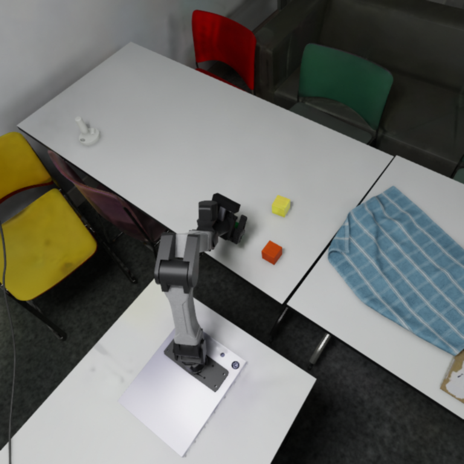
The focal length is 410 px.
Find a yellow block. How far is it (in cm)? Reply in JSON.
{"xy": [280, 202], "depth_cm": 144.4}
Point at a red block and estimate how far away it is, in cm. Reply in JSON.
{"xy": [273, 252], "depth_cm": 134.0}
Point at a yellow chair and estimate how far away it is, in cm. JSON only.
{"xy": [64, 242], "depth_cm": 180.2}
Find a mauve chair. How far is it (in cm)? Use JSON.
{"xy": [126, 220], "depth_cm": 172.9}
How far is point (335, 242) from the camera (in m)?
1.37
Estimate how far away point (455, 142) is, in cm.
201.3
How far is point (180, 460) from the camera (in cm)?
108.0
